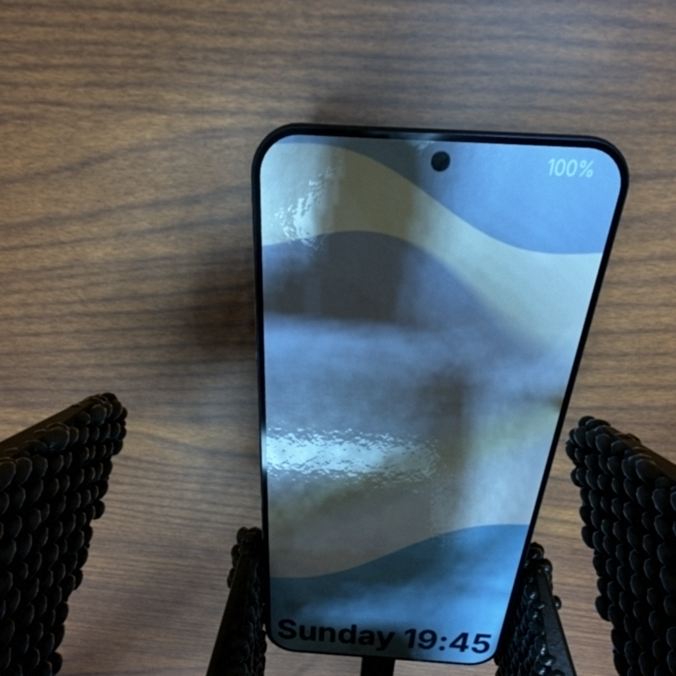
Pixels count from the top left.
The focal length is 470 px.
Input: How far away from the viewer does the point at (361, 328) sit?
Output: 4.2 inches
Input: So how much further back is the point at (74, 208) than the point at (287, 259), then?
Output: 2.7 inches
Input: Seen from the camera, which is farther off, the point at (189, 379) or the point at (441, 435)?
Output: the point at (189, 379)
